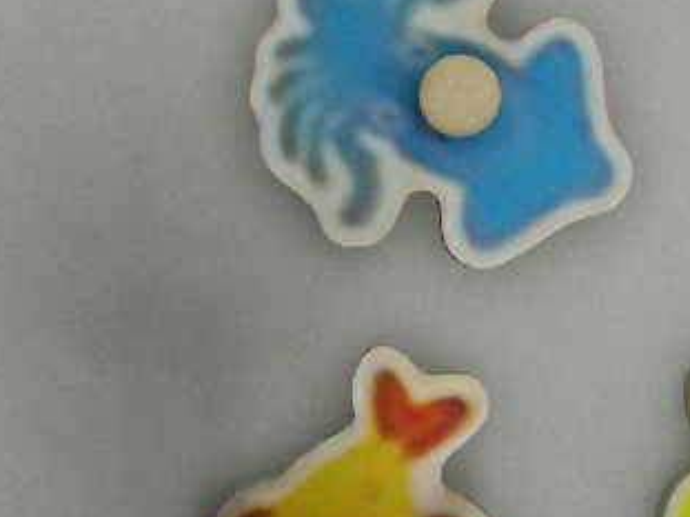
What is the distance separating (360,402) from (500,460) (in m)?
0.026

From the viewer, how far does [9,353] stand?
159 mm

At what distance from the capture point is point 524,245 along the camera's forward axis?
152 millimetres

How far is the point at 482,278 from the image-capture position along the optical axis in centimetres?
15.7

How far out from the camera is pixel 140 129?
0.521 feet

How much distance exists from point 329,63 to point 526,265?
0.152 feet

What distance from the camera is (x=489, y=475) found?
0.156 metres

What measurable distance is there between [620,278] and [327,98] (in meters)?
0.056

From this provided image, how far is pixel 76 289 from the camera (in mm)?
159

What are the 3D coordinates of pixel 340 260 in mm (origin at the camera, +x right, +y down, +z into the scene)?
(-1, 0, 157)

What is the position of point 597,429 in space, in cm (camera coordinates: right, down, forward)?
(4.2, 2.8, 15.6)

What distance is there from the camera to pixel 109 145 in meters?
0.159

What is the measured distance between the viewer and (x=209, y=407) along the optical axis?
6.21 inches

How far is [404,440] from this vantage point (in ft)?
0.500

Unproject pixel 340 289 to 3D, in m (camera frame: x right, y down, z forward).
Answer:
(-0.001, 0.005, 0.157)
